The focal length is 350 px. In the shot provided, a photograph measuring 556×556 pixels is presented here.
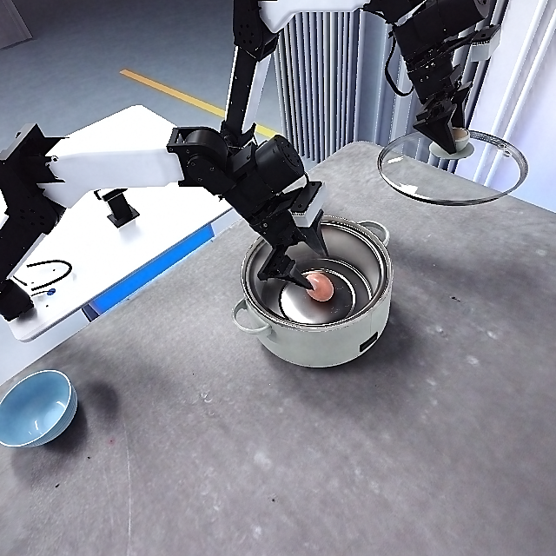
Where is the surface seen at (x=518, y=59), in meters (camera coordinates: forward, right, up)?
(1.160, 0.801, 0.729)

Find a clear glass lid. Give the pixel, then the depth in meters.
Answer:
(433,175), 0.556 meters

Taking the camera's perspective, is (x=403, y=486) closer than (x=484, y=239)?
Yes

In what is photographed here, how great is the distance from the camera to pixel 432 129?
55.2cm

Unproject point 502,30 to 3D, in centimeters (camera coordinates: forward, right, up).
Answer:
(116.1, 74.9, 82.5)

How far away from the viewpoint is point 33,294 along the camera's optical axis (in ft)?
2.46

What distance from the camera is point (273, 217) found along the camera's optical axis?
485mm

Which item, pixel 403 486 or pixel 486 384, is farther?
pixel 486 384

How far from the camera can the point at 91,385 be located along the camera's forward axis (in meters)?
0.61

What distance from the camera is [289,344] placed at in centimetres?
51.8

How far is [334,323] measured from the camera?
48.9 centimetres

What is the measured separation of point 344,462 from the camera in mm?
491

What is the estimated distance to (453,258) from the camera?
69.8cm

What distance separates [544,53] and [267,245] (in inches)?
47.13

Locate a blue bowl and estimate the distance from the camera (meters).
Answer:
[36,420], 0.579 meters

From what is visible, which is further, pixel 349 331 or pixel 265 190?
pixel 349 331

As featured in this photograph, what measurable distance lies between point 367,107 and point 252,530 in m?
1.83

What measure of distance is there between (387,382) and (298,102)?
1.89m

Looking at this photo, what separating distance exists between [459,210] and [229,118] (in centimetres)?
55.9
